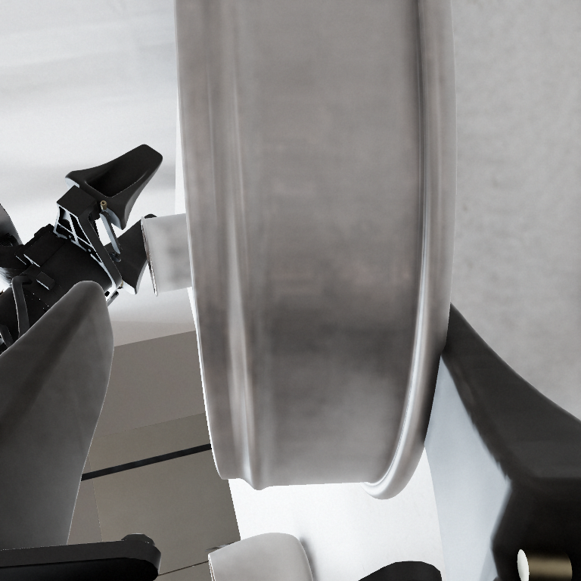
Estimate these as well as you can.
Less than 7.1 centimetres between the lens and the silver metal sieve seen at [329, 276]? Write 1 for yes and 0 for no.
0
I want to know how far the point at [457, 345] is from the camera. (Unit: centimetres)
12.4
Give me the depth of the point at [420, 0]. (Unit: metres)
0.112
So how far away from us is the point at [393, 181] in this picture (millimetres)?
117
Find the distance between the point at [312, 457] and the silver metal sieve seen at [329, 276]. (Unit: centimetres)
5.3
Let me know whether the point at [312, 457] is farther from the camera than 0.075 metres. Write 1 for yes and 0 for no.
1
